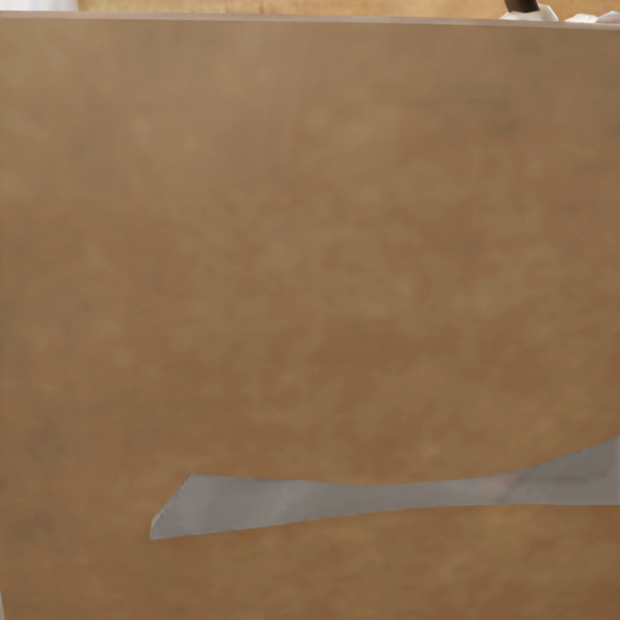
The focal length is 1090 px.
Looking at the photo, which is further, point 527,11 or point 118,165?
point 527,11

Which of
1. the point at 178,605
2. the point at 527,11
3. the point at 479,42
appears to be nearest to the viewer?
the point at 479,42

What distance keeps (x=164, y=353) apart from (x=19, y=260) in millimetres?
47

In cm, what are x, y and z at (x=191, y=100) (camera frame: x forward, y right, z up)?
(26.2, -2.9, 5.0)

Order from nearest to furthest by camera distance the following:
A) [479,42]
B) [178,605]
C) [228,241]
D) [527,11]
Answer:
1. [479,42]
2. [228,241]
3. [178,605]
4. [527,11]

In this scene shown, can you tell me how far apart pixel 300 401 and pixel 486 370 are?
5.4 cm

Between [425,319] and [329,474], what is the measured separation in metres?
0.060

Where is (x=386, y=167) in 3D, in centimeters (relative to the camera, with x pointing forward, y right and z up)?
(27.6, 1.9, 3.6)

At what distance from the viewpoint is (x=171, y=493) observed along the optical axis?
0.327 meters

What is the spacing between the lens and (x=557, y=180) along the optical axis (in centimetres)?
28.4

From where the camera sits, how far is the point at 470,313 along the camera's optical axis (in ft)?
0.994

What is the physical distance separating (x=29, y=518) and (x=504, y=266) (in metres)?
0.160

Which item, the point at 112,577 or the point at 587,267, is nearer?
the point at 587,267

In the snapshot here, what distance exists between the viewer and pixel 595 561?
0.358 metres

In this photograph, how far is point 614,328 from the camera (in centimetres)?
31.1

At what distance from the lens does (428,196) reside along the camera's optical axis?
0.282m

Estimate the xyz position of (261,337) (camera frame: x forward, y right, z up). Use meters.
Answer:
(0.299, -0.013, -0.008)

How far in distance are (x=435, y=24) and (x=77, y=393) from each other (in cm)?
14.0

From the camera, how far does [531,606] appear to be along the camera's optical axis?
367 mm

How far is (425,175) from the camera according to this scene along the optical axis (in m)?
0.278

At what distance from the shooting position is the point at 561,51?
265mm

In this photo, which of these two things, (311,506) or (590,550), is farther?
(590,550)

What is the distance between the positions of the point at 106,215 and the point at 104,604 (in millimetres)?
142
